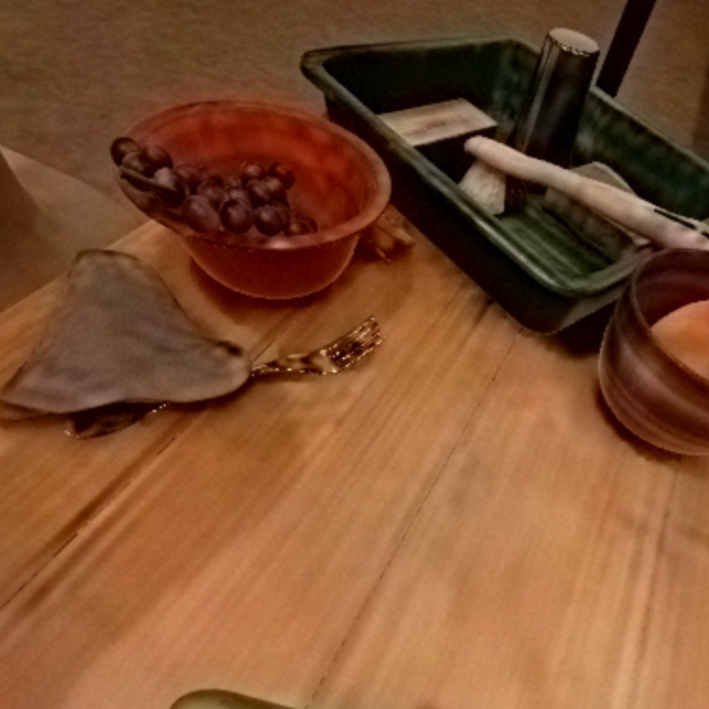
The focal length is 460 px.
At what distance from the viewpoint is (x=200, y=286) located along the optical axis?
387 millimetres

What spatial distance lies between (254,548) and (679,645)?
9.72 inches

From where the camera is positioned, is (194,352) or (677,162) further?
(677,162)

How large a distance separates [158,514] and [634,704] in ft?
0.90

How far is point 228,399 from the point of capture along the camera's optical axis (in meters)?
0.31

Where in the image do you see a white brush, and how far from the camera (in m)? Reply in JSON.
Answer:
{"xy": [484, 168], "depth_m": 0.469}

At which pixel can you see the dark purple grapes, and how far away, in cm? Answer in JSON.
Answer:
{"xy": [205, 185], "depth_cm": 28.7}

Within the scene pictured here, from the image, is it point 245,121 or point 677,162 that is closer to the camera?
point 245,121

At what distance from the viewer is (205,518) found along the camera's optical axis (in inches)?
9.99

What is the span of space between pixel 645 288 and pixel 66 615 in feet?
1.29

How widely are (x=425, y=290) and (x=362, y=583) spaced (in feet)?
0.82

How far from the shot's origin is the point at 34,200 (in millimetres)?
635

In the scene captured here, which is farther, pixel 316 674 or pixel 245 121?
pixel 245 121

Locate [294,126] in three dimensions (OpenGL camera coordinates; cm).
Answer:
(-3.3, 14.7, -41.0)

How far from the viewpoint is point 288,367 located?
32.3 cm

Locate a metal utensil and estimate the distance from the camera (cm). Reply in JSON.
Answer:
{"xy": [313, 365], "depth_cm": 33.2}

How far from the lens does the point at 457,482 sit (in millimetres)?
273

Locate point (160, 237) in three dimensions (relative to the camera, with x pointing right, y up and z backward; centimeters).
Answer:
(-13.7, 7.2, -42.3)

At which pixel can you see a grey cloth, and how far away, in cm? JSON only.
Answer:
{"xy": [123, 316], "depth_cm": 33.9}

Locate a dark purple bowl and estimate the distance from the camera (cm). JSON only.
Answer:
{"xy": [677, 409], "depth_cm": 24.2}

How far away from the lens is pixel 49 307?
363 millimetres

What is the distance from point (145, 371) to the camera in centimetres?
30.1
